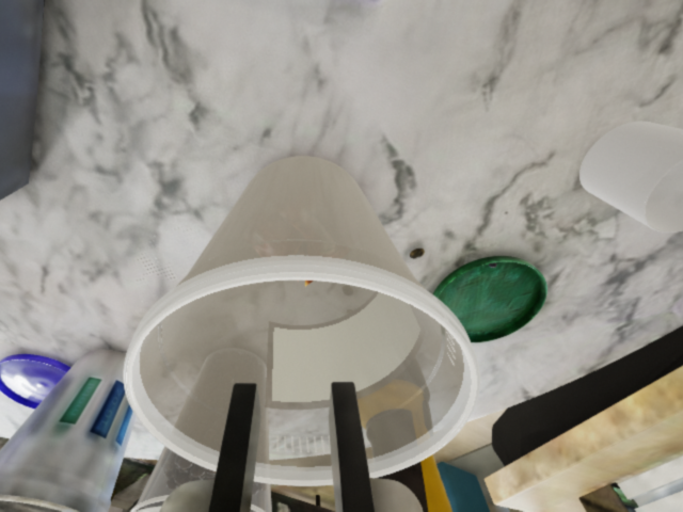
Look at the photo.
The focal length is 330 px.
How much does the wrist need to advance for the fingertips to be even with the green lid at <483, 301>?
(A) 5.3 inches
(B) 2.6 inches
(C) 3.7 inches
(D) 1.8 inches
A
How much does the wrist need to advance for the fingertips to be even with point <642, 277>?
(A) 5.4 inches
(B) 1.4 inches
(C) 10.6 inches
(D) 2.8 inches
A
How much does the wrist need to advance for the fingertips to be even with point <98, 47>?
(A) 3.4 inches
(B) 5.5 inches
B
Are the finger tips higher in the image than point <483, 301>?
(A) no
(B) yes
A
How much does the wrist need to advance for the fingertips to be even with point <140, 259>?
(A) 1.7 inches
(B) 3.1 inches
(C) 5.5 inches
C
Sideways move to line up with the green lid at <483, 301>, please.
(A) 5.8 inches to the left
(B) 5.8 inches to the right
B
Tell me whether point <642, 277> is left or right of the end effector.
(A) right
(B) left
A
